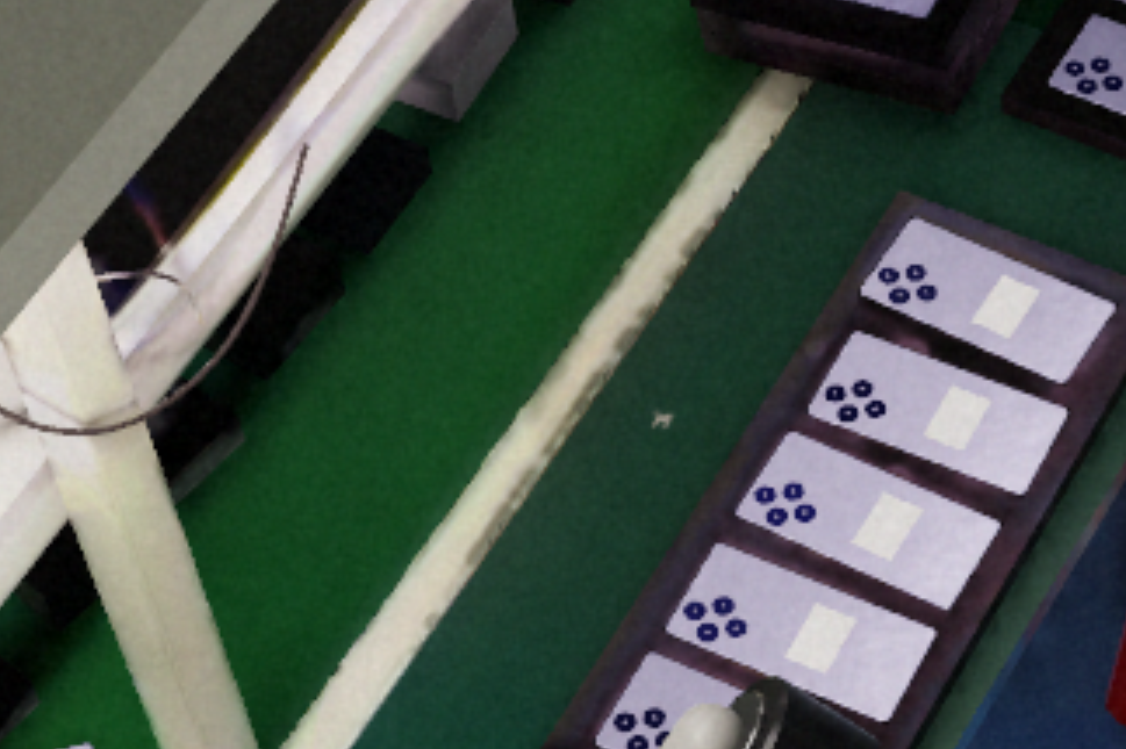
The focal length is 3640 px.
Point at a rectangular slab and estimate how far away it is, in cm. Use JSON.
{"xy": [793, 395], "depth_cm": 243.2}
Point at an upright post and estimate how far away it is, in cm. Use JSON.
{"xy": [123, 527], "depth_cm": 194.4}
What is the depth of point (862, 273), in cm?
248.9
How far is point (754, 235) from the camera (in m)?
2.542
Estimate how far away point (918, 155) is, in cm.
257.3
